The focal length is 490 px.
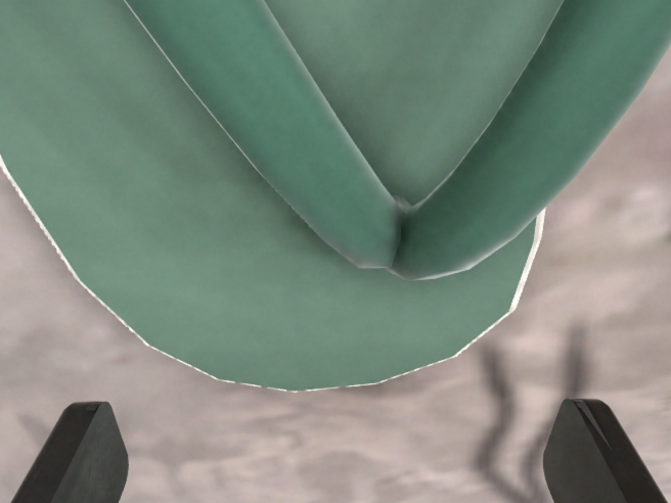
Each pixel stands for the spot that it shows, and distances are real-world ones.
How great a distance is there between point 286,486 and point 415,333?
93 millimetres

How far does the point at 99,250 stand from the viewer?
0.272 ft

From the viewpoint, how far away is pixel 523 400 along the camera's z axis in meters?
0.138

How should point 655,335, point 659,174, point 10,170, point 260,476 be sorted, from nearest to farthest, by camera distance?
point 10,170, point 659,174, point 655,335, point 260,476

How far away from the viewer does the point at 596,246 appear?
0.365 feet

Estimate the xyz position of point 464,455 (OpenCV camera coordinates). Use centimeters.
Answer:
(3.9, 6.2, 15.1)

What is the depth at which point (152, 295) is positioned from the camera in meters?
0.088

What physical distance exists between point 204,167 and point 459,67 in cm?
4.0

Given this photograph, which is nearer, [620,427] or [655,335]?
[620,427]

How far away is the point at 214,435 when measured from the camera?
0.144 meters

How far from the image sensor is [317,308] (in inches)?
3.56

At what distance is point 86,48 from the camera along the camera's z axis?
65 millimetres

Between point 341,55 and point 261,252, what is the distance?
1.36 inches

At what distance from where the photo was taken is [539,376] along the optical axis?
134 millimetres

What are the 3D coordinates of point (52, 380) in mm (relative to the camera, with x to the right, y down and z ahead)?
(-76, 35, 131)

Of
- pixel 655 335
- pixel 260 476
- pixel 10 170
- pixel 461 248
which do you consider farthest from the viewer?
pixel 260 476

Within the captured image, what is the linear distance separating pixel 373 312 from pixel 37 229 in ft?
0.247

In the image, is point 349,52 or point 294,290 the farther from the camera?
point 294,290

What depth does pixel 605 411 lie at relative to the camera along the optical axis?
8.4 cm

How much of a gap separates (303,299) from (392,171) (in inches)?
1.14

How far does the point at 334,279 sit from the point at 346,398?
0.061 m

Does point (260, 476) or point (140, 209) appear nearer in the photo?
point (140, 209)

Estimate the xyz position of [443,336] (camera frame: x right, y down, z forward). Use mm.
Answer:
(21, 16, 95)
